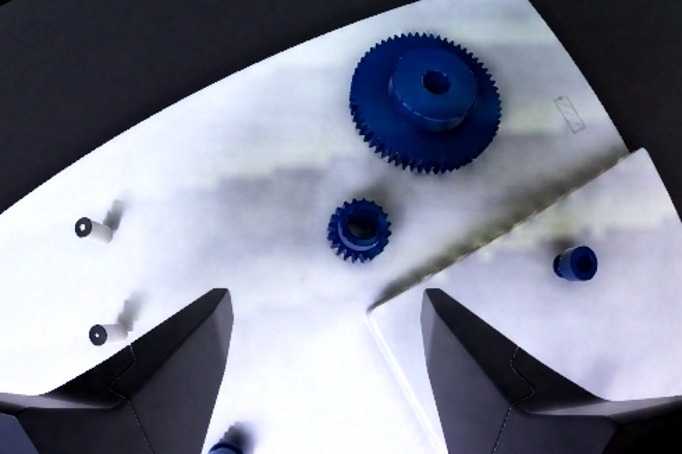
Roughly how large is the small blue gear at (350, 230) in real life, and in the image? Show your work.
Actual size ≈ 2.3 cm
Edge pixels: (327, 230), (389, 230)
Size in the image = 389 − 327 = 62 px
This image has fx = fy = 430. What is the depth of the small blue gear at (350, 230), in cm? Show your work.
Depth = focal length × actual size ÷ size in the image = 430 × 2.3 ÷ 62 = 16.0 cm
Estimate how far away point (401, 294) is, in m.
0.15
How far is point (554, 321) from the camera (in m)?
0.15
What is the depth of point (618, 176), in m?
0.16
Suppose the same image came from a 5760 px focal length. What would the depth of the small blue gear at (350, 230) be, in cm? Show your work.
Depth = focal length × actual size ÷ size in the image = 5760 × 2.3 ÷ 62 = 213.7 cm
